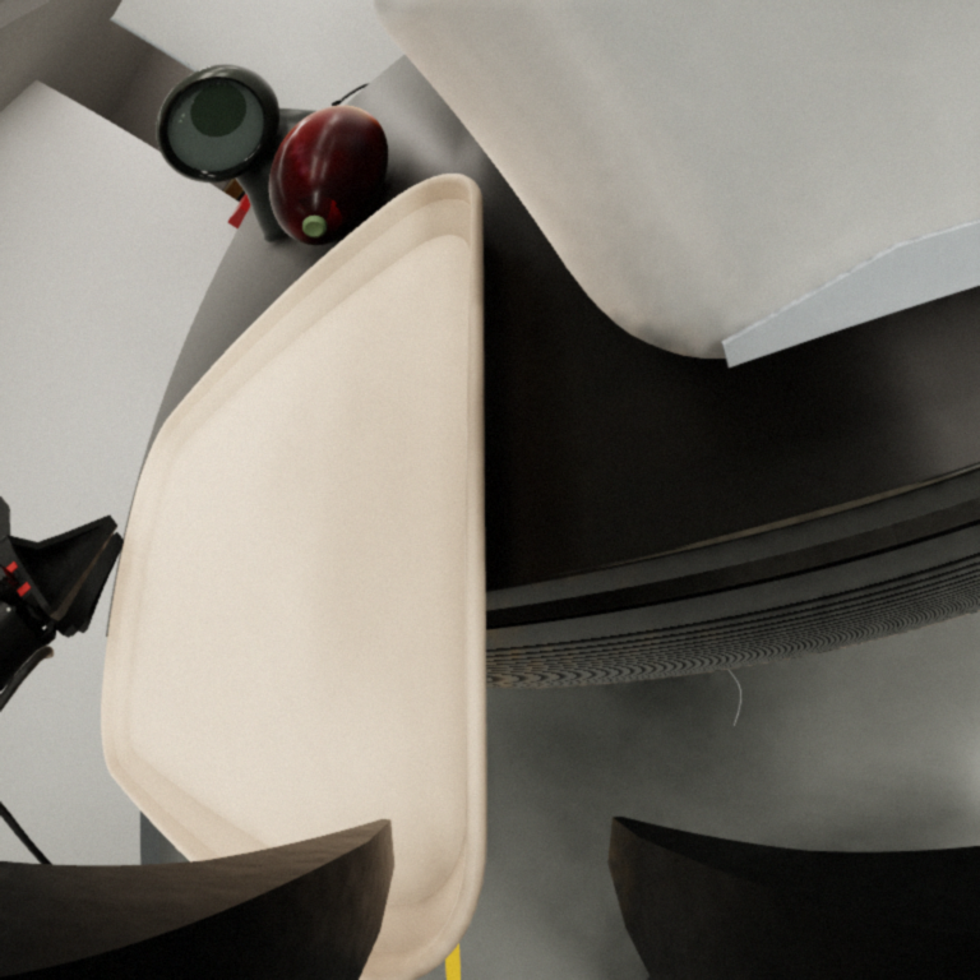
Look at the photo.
In the eye-in-hand camera, the up/down gap between the gripper's aim and the beige tray at (360, 375) is 10.7 cm up.
In the end effector's own frame, reaching the dark red mango at (348, 158) takes a move of 6.9 cm left, 22.7 cm up and 10.4 cm forward.
Compared with the jaws, the beige tray at (360, 375) is off to the left.
My fingers reach point (195, 97) once I move 21.5 cm left, 35.8 cm up and 13.2 cm forward.
